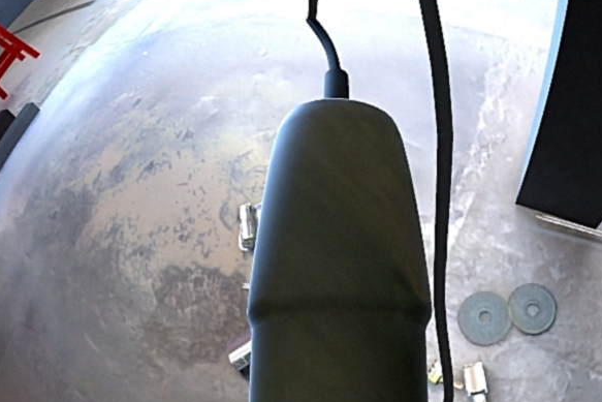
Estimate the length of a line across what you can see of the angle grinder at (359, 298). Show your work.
True size ≈ 5.7 cm
Endpoints: (249, 292), (431, 303)
Size in the image = √((431 − 249)² + (303 − 292)²) = 182 px
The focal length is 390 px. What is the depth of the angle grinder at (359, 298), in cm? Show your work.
Depth = focal length × true size ÷ size in the image = 390 × 5.7 ÷ 182 = 12.2 cm
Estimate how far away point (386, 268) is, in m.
0.113
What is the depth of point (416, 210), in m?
0.135
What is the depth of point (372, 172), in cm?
12.8
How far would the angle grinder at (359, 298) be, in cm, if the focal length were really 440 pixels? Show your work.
Depth = focal length × true size ÷ size in the image = 440 × 5.7 ÷ 182 = 13.8 cm
